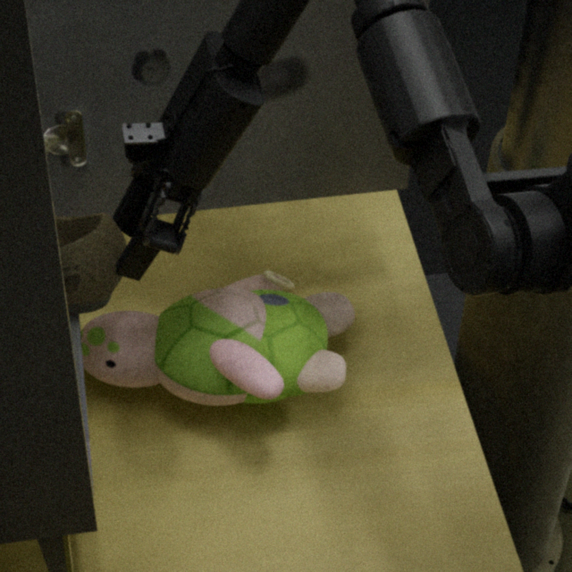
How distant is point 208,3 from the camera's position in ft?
3.445

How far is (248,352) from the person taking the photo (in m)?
1.101

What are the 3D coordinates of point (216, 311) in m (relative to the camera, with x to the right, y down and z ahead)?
(-0.066, 0.024, 1.146)

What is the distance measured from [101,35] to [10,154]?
38.7cm

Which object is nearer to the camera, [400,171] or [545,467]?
[400,171]

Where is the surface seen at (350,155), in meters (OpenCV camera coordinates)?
(0.064, -0.129, 1.195)

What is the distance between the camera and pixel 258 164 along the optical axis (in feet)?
3.871

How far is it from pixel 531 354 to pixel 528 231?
0.444 m

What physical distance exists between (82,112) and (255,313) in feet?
0.805

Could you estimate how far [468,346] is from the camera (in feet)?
4.230

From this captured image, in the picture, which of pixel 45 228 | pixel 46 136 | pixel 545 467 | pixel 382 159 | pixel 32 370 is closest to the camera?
pixel 45 228

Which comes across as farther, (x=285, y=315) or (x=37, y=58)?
(x=285, y=315)

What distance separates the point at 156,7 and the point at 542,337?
19.57 inches

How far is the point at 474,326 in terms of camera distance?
4.151 ft

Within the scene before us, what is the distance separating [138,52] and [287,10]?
0.641 feet

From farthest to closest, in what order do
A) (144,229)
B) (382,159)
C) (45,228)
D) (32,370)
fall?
(382,159), (144,229), (32,370), (45,228)

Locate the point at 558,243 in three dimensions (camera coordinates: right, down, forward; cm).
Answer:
(18.3, -2.8, 81.2)

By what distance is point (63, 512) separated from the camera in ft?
3.020

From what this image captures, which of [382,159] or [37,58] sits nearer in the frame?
[37,58]

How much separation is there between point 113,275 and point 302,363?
196 mm

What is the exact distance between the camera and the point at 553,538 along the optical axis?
154.8 cm

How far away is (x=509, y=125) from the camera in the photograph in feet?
3.671

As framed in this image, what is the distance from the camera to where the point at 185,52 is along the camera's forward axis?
1.079 meters
